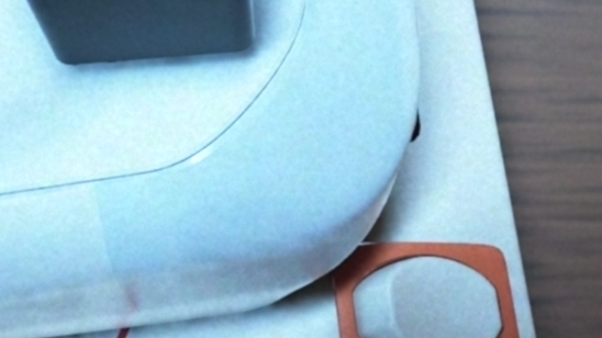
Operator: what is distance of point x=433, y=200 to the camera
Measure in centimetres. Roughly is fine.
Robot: Approximately 12cm.
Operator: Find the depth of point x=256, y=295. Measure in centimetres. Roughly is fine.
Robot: Maybe 10cm.
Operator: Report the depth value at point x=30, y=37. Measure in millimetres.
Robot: Point x=30, y=37 sits about 85mm away.
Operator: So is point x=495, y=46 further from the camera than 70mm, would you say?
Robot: yep
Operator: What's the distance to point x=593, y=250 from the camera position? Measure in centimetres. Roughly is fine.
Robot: 14cm or so.
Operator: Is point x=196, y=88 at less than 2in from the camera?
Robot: nope
